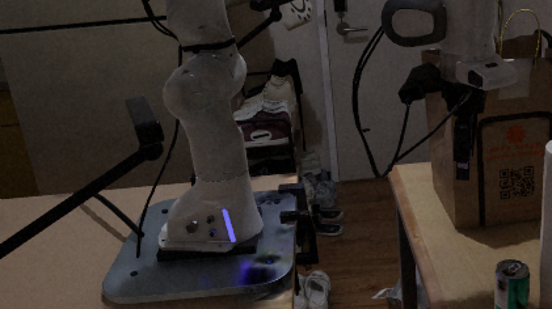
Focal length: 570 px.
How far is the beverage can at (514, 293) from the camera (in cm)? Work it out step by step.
Actual span ≈ 5.6 cm
Endpoints: (494, 293), (529, 293)
Span in the image = 529 − 494 = 35 px
Distance from the camera = focal length × actual span ÷ span in the image = 570 × 5.6 ÷ 35 = 91.2 cm
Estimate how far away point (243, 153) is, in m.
1.179
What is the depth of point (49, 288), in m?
1.155
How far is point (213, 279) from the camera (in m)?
1.107
